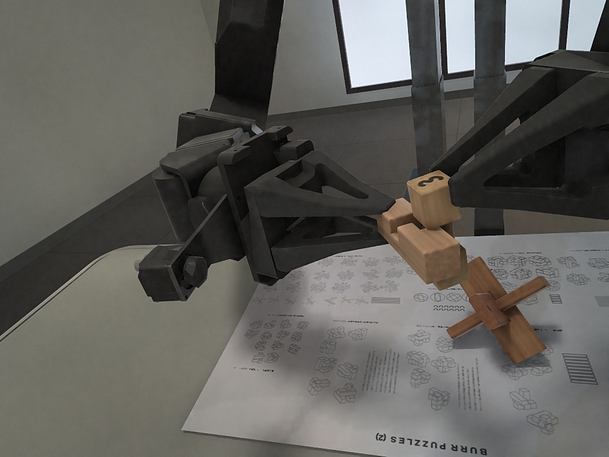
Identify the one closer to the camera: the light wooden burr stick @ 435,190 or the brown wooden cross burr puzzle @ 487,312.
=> The light wooden burr stick, by the look of it.
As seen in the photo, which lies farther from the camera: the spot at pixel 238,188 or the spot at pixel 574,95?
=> The spot at pixel 238,188 is the more distant one.
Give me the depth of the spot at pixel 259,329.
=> Depth: 43.9 centimeters.
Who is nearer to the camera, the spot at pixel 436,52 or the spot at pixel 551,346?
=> The spot at pixel 551,346 is closer to the camera.
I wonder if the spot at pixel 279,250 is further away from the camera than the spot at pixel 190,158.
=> No.
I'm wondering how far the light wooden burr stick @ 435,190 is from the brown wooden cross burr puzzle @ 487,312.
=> Roughly 16.1 centimeters in a straight line.
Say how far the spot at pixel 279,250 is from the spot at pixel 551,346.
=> It's about 25.3 centimeters.
